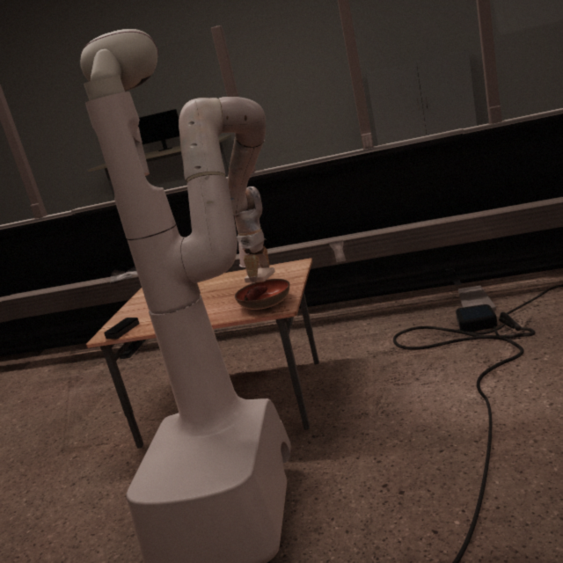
more distant: the black charger near (477, 317) or the black flat box near (120, 328): black charger
depth to pixel (150, 282) (centimetres): 157
nearer to lens (pixel (251, 206) / pixel (144, 482)): pixel (144, 482)
depth reading for pixel (223, 513) (centimetres): 143
viewer distance to pixel (125, 40) (centimetres): 149
camera depth of pixel (175, 288) (centimetres): 158
